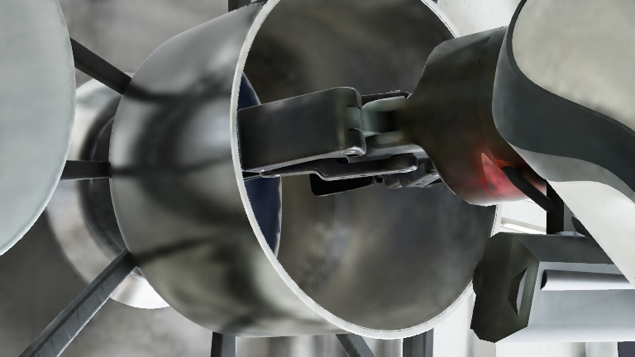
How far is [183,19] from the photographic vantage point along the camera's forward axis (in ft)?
3.84

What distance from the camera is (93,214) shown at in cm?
109.7

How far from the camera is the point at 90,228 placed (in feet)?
3.59

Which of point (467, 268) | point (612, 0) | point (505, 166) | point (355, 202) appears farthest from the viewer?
point (355, 202)

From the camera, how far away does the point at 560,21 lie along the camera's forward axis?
2.480ft

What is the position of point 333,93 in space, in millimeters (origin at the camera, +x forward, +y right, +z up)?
(930, 7, 36)

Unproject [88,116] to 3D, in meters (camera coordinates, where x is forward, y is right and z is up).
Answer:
(1.106, -0.114, 0.031)

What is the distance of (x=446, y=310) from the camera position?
1016 mm

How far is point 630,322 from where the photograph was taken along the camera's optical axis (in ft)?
3.13

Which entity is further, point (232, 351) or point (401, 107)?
point (232, 351)

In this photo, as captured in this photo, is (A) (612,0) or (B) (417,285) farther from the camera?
(B) (417,285)

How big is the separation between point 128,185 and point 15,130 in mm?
73

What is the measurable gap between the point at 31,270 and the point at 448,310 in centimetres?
20.9

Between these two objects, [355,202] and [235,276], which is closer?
[235,276]

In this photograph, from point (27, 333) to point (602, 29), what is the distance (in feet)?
1.38

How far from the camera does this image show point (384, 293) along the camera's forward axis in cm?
106.2

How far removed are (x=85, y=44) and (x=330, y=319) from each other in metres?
0.24

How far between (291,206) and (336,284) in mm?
45

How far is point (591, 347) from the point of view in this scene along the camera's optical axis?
130.2 cm

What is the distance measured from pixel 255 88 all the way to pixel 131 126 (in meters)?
0.11

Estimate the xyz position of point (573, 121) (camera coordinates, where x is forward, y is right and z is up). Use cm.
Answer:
(73.9, 8.5, 1.9)

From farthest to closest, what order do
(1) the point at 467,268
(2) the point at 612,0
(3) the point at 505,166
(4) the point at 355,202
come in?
(4) the point at 355,202 > (1) the point at 467,268 > (3) the point at 505,166 > (2) the point at 612,0

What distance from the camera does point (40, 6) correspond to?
941 millimetres
